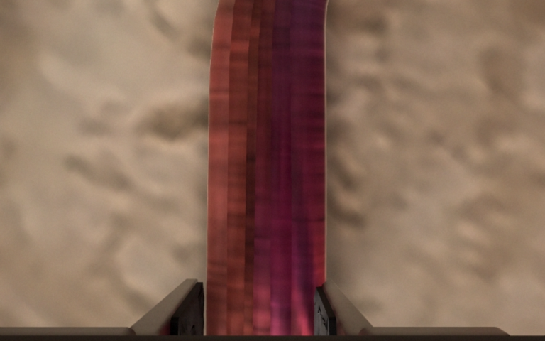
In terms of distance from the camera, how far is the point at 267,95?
15.3 cm

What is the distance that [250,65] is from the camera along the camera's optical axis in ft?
0.50

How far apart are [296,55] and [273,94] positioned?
1.3 cm

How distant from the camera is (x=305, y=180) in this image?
153mm

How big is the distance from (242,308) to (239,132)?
0.184ft

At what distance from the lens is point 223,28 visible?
0.15 metres

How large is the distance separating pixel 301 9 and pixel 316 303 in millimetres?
88

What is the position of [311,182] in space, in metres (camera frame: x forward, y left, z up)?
(0.153, -0.012, -0.004)

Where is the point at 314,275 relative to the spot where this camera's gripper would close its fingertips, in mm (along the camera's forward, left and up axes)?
(-9, -18, 16)

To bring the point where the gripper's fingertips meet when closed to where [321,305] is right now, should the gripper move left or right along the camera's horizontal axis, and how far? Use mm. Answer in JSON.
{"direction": "right", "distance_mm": 18}

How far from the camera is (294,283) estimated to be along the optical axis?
0.514 ft

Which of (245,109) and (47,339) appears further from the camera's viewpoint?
(245,109)

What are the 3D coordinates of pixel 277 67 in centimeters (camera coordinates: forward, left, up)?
(15.1, -0.2, 3.1)

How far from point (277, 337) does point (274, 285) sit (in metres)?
0.08

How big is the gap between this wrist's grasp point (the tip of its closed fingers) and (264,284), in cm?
1.5

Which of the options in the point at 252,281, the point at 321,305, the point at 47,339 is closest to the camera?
the point at 47,339

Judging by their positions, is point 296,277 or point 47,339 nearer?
point 47,339

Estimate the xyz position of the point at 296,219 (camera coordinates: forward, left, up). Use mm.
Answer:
(155, -8, -15)

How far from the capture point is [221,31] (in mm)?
155

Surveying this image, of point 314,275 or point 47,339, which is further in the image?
point 314,275

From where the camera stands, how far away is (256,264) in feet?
0.52

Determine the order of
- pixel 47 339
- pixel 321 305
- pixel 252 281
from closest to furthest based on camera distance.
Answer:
pixel 47 339, pixel 321 305, pixel 252 281

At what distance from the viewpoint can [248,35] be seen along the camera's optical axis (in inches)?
6.00

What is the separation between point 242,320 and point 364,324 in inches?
2.25

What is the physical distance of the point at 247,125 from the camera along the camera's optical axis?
0.15 meters

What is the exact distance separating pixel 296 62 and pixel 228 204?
0.161 ft
